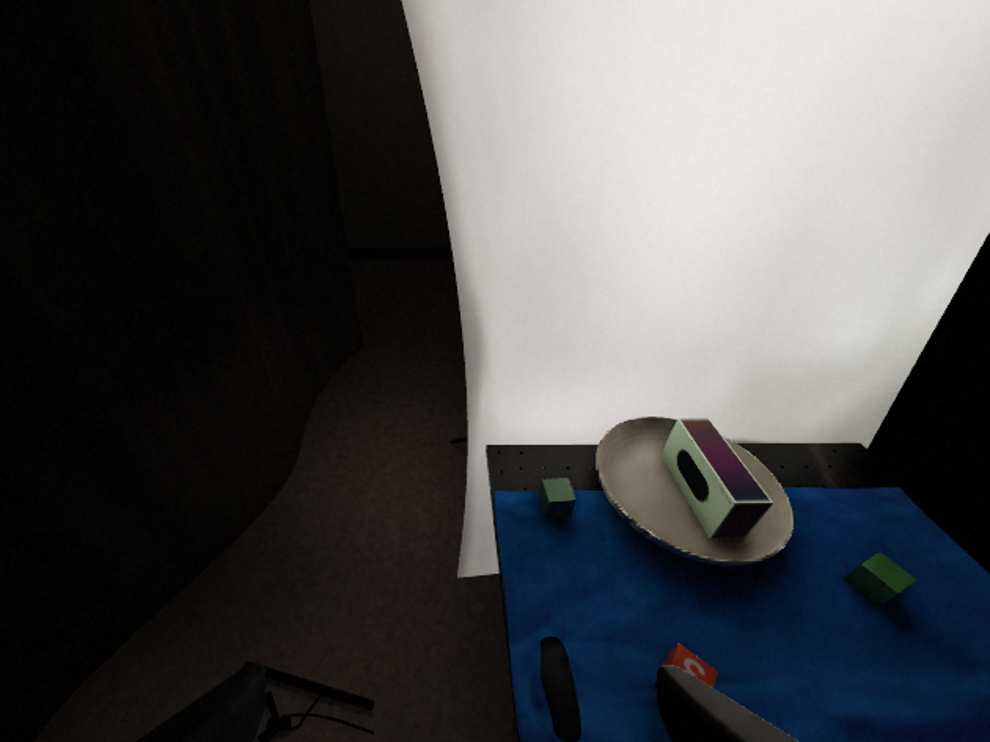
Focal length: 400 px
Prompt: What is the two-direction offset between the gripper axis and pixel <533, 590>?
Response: right: 8.2 centimeters; down: 13.8 centimeters

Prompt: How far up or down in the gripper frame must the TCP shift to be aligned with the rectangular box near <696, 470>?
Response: down: 3.6 centimeters

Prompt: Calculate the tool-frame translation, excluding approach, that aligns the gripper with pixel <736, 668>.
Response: right: 24.1 centimeters; down: 17.7 centimeters

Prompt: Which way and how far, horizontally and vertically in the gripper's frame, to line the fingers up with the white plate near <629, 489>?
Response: right: 21.4 centimeters; down: 6.6 centimeters

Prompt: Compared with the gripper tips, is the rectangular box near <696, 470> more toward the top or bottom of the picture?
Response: top

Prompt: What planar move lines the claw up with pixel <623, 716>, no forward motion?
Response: right: 13.6 centimeters; down: 19.6 centimeters

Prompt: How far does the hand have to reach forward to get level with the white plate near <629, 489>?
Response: approx. 38.1 centimeters

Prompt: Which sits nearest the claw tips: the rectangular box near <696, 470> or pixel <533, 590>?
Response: pixel <533, 590>

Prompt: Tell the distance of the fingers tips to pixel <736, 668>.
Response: approx. 38.6 centimeters

